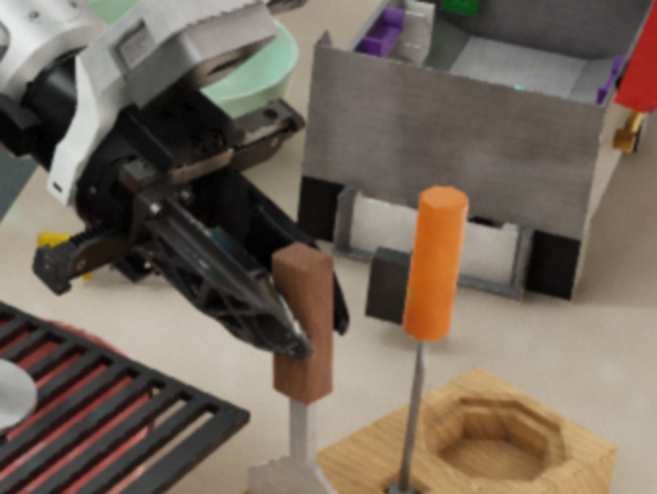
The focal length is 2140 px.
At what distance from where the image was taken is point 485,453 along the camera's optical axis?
861 millimetres

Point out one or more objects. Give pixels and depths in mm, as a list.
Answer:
- barbecue (560,102): 963 mm
- red-handled utensil (6,391): 795 mm

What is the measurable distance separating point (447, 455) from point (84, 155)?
8.31 inches

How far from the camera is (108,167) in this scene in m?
0.736

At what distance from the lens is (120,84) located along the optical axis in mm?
730

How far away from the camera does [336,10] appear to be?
1.268 m

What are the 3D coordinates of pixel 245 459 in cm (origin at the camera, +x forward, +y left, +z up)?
(88.1, 3.4, -8.8)

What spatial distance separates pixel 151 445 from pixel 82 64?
0.146 m

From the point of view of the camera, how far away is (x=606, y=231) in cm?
107.2

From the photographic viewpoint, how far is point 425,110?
0.985 m

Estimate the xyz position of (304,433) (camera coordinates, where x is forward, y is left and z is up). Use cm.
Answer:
(74.5, 0.8, -6.5)

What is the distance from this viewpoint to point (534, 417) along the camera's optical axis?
861mm

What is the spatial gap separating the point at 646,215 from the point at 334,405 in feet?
0.807

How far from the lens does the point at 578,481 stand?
2.714 ft

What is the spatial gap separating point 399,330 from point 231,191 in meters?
0.238
